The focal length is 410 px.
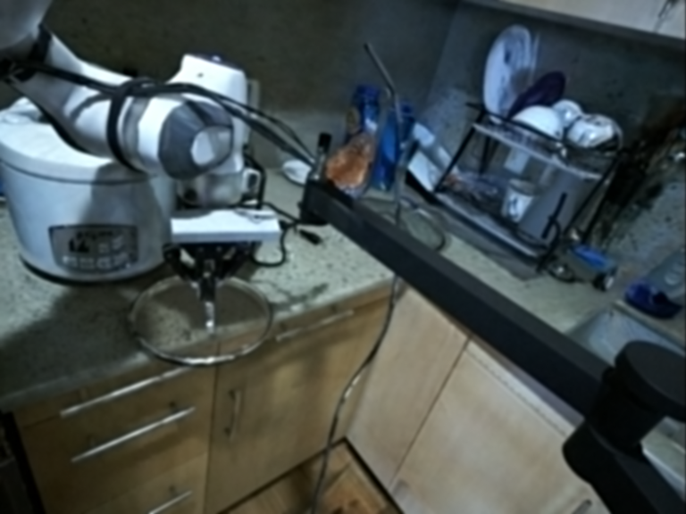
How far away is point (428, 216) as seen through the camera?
128.9 centimetres

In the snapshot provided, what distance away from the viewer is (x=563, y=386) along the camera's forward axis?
0.208m

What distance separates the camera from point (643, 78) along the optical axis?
1.079 meters

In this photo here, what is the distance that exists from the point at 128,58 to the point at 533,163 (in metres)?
1.196

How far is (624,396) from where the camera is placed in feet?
0.606

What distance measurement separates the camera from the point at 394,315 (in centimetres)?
113.5

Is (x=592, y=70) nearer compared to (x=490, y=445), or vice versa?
(x=490, y=445)

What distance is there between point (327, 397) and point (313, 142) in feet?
2.689

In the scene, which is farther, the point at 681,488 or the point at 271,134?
the point at 681,488

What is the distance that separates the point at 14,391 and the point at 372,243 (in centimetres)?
53.0

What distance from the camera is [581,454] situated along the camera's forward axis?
0.200 metres

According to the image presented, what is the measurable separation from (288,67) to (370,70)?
0.321 metres

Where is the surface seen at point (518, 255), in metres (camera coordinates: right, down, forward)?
(0.518, -0.004, 1.200)

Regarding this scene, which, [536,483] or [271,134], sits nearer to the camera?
[271,134]

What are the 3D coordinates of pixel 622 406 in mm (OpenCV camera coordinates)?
(127, 68, 185)

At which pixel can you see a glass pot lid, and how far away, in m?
(224, 324), 0.645 m

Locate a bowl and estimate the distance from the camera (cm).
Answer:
(601, 131), 100.9 cm

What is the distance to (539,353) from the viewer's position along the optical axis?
21.5 centimetres

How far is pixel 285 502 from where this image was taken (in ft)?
4.256

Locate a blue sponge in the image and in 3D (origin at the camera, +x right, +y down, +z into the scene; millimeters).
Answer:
(586, 254), at (661, -6, 1105)
